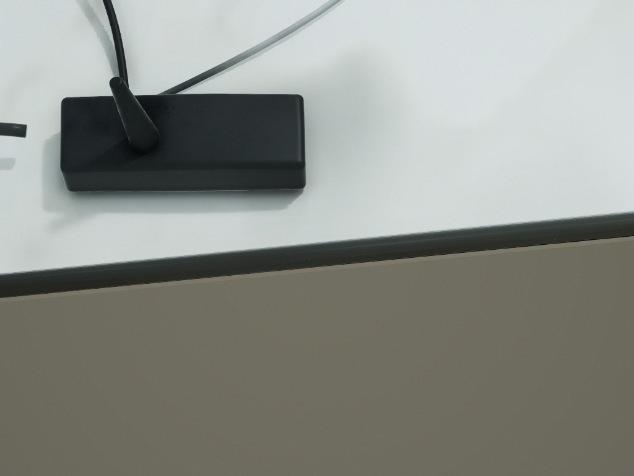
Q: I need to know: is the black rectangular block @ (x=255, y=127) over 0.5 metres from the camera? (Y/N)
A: Y
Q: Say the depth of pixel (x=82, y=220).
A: 0.816 metres
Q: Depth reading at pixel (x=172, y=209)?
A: 0.818 metres
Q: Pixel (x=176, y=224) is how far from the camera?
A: 0.813 metres
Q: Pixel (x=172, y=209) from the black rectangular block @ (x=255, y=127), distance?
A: 0.072 metres
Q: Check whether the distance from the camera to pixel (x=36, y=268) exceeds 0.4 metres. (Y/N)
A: Y
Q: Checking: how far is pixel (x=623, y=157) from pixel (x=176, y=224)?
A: 0.282 metres
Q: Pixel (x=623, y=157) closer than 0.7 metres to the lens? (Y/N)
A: N
